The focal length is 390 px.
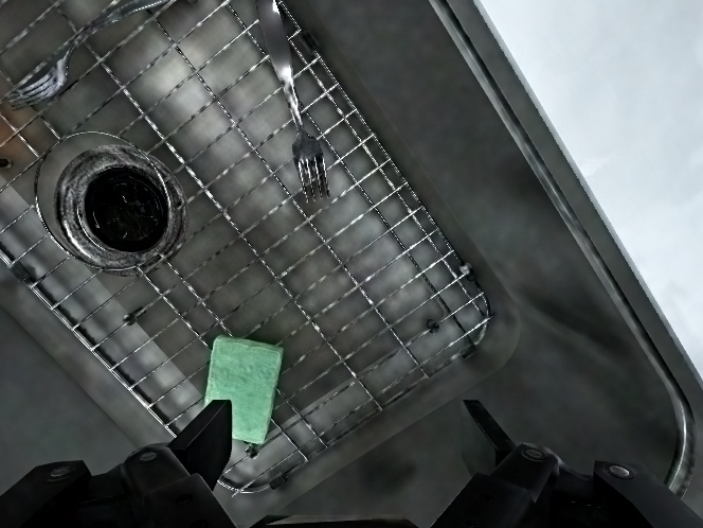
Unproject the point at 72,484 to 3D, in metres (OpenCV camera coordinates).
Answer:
(-0.064, 0.051, 0.094)

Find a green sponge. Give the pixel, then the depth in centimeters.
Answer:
(238,380), 39.5 centimeters

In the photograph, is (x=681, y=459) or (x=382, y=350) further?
(x=382, y=350)

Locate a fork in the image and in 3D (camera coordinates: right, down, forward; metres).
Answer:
(272, 22), at (-0.067, -0.206, 0.327)

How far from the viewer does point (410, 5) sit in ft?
0.581

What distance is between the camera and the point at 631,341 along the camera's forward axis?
0.208m

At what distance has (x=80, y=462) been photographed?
101 mm

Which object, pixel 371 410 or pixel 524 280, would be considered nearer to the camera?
pixel 524 280

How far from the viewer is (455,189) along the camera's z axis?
11.73 inches

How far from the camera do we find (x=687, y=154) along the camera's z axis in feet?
0.502

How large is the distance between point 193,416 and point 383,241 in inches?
11.23

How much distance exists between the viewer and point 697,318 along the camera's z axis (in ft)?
0.557

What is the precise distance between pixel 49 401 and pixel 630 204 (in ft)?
1.488

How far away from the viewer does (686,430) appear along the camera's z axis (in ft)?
0.685

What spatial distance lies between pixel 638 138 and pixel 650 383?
0.146 m

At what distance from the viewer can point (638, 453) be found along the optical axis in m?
0.239

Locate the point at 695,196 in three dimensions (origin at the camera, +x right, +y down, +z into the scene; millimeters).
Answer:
(141, -28, 157)

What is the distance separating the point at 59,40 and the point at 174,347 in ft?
1.019

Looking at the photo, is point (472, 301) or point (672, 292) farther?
point (472, 301)

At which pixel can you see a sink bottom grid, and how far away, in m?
(304, 37), 0.332 m
